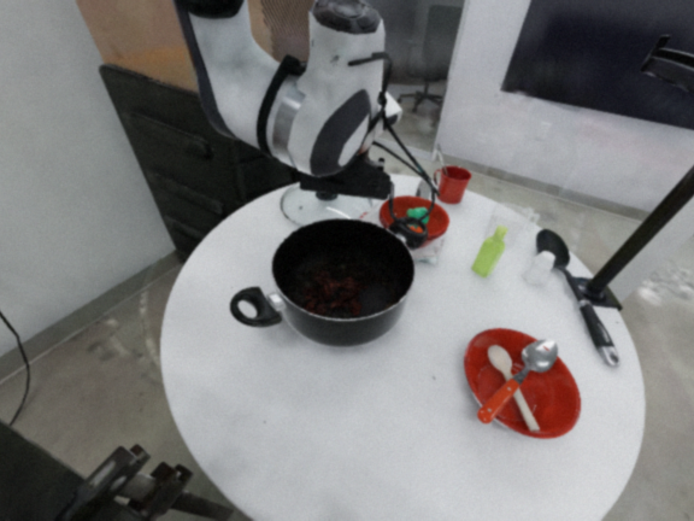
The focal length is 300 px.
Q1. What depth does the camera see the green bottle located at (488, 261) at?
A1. roughly 603 mm

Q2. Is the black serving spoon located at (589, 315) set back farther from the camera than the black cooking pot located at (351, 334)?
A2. yes

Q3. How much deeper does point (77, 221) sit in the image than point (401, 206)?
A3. roughly 456 mm

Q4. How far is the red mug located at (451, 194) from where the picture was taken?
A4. roughly 821 mm

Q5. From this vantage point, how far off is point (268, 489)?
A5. roughly 369 mm

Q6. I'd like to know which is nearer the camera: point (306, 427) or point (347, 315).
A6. point (306, 427)

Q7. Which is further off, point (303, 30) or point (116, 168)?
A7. point (116, 168)

